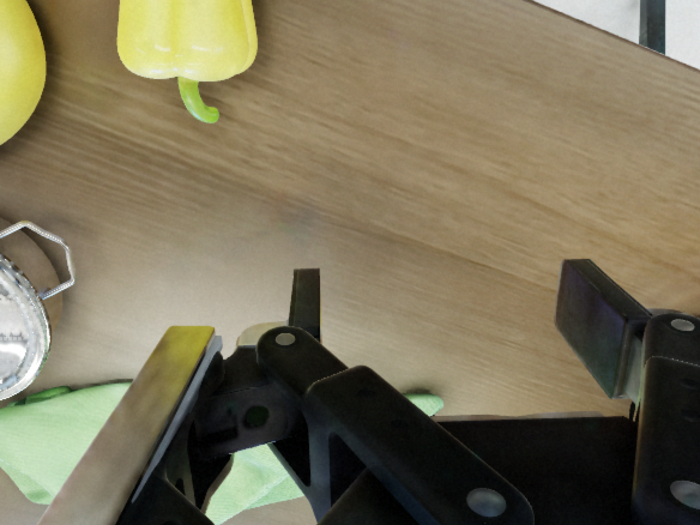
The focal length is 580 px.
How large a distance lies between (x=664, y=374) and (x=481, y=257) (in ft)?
0.585

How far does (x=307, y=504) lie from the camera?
371 mm

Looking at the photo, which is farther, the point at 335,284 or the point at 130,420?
the point at 335,284

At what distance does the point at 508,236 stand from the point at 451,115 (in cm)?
6.4

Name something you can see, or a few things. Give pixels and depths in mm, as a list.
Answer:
- yellow bell pepper (206, 2): 183 mm

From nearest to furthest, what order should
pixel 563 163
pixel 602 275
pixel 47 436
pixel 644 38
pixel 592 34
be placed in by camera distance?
pixel 602 275 < pixel 592 34 < pixel 563 163 < pixel 47 436 < pixel 644 38

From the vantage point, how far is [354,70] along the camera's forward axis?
23.3 cm

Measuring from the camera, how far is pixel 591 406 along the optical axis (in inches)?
12.69

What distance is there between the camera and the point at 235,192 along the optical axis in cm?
26.0

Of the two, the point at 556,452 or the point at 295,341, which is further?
the point at 295,341

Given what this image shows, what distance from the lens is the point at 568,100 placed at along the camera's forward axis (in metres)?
0.238

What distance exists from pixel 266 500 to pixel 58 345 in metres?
0.163

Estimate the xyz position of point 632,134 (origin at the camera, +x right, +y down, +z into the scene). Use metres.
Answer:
(0.115, -0.052, 0.245)

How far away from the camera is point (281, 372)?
10.9 cm

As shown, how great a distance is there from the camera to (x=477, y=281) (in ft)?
0.926

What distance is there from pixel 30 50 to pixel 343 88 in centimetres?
11.9

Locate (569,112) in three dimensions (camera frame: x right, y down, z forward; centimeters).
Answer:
(8.8, -6.1, 24.1)

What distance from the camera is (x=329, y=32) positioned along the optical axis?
0.740ft
